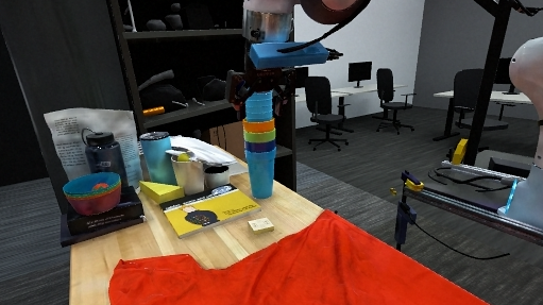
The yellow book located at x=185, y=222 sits 71.6 cm from the camera.
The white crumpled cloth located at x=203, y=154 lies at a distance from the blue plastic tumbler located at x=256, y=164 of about 18.2 cm.
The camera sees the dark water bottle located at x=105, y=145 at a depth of 79.2 cm.
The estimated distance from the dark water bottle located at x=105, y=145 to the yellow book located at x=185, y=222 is 32.3 cm.
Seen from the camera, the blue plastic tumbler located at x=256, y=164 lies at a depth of 80.8 cm.
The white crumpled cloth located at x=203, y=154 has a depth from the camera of 87.9 cm.
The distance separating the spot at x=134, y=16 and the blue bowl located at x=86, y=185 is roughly 133.9 cm.
